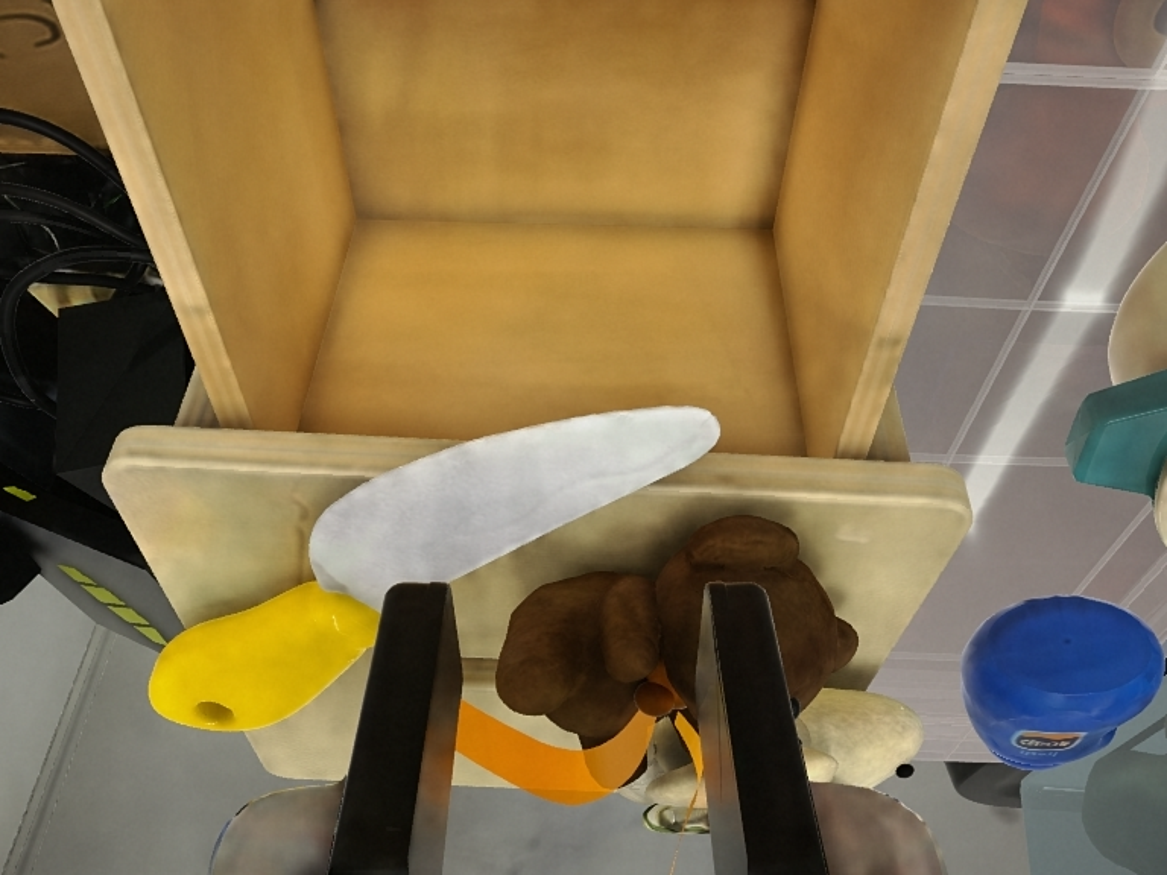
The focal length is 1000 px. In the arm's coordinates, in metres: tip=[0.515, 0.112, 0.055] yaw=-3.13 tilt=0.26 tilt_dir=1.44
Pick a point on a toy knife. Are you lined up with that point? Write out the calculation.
Toy knife: pixel (588, 458)
Going straight down, the gripper lands at: (605, 45)
Offset right in the picture ≈ 0.000 m
Offset up in the picture ≈ -0.010 m
Picture right, in the arm's axes = (cos(yaw), sin(yaw)) = (cos(-3.13), sin(-3.13)) = (-1.000, -0.012)
Picture up, in the arm's axes = (-sin(yaw), cos(yaw)) = (0.012, -1.000)
Move = offset right * picture right + offset up * picture up = 0.000 * (-1.000, -0.012) + (-0.010) * (0.012, -1.000) = (0.000, 0.010) m
Goal = tip + move = (0.515, 0.112) + (0.000, 0.010) = (0.515, 0.122) m
Length of the move = sqrt(0.000^2 + 0.010^2) = 0.010 m
Lined up (within 0.02 m)? 0.010 < 0.02, so yes
